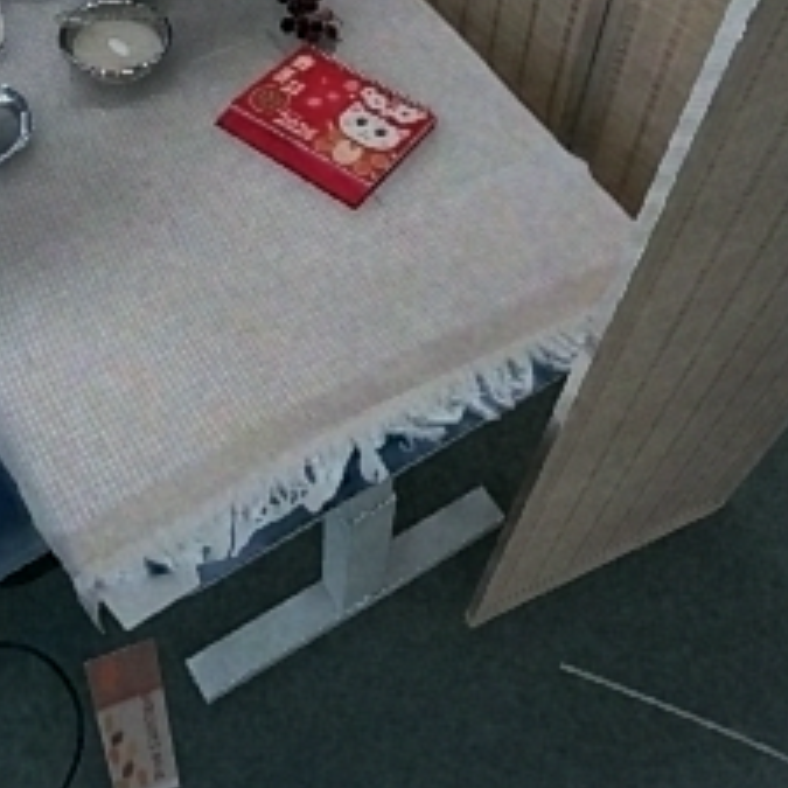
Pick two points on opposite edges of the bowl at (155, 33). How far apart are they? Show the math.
Actual size ≈ 12.3 cm
Edges: (63, 56), (167, 48)
Size in the image = √((167 − 63)² + (56 − 48)²) = 104 px
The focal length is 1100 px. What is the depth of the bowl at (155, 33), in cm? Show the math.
Distance from the camera = focal length × actual size ÷ size in the image = 1100 × 12.3 ÷ 104 = 130.1 cm
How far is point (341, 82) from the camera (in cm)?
135.5
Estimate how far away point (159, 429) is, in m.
1.093
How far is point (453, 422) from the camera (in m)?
1.119
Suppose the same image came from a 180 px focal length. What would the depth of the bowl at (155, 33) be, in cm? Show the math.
Distance from the camera = focal length × actual size ÷ size in the image = 180 × 12.3 ÷ 104 = 21.3 cm
